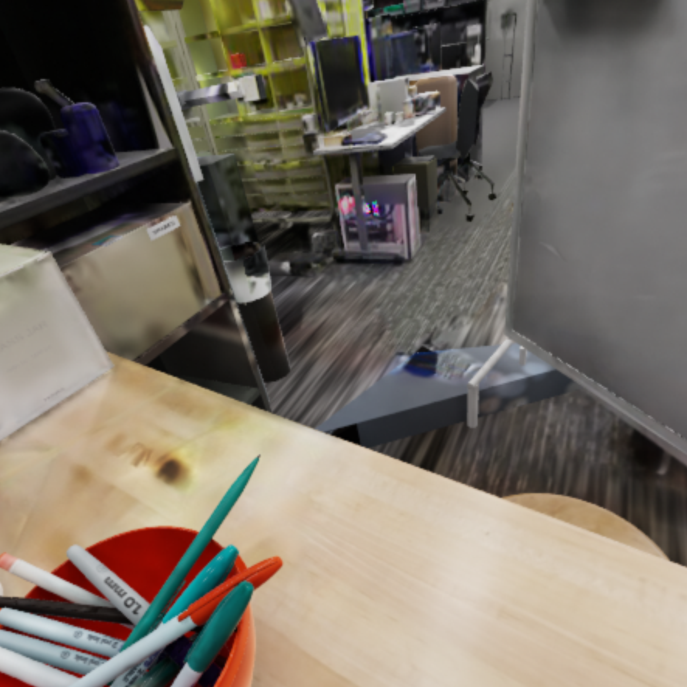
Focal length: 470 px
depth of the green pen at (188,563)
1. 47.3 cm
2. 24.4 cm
2
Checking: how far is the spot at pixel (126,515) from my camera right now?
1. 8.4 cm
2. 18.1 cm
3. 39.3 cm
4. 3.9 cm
3
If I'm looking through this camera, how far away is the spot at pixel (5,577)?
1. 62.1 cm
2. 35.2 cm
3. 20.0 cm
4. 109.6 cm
2
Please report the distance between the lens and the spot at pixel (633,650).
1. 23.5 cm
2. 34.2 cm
1
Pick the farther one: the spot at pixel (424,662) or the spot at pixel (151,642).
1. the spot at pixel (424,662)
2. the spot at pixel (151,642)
1
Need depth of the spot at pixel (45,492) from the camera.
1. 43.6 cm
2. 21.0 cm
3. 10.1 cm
1
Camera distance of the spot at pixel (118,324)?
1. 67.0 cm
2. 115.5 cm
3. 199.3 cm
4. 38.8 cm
2
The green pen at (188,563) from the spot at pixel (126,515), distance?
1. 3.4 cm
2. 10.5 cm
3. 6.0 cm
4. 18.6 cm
4
